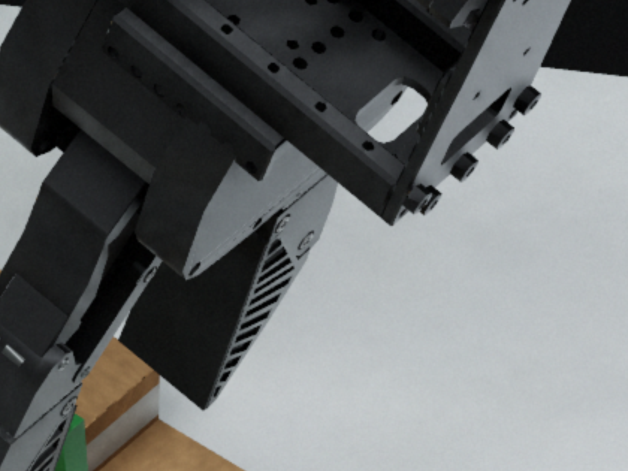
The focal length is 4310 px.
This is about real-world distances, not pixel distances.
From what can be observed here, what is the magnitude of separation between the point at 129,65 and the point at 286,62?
0.031 metres

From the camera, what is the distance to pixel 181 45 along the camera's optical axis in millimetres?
835

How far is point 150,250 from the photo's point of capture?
870 millimetres

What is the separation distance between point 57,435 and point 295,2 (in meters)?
0.129

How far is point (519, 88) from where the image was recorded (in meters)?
0.836

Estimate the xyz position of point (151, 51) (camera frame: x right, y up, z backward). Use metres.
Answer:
(-0.031, 0.036, -0.837)

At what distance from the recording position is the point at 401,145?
835 mm

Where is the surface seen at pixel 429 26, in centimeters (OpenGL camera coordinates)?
(2.3, 4.1, -84.3)

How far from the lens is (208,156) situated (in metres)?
0.841

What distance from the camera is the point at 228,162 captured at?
2.755ft

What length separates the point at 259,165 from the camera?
835mm

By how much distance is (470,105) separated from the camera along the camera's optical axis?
2.656 ft

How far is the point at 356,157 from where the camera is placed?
820mm

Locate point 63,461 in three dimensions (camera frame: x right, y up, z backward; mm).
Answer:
(-58, -53, -1002)

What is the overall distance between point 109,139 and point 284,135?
1.70 inches

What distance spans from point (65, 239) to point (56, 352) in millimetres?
26
